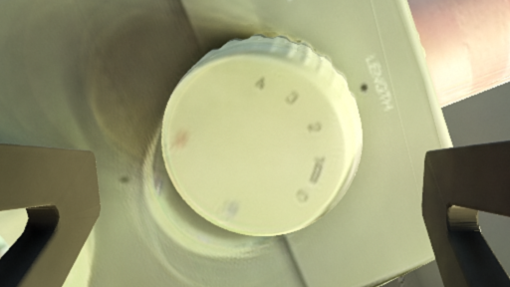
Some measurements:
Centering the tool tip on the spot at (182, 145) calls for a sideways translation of 2.1 cm to the left.
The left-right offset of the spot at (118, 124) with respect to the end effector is 4.7 cm to the left.
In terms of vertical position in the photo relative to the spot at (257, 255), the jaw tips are further up.
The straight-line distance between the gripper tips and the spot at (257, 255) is 5.4 cm.
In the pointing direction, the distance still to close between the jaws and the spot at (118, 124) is 3.7 cm.
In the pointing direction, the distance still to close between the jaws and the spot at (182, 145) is 1.7 cm.
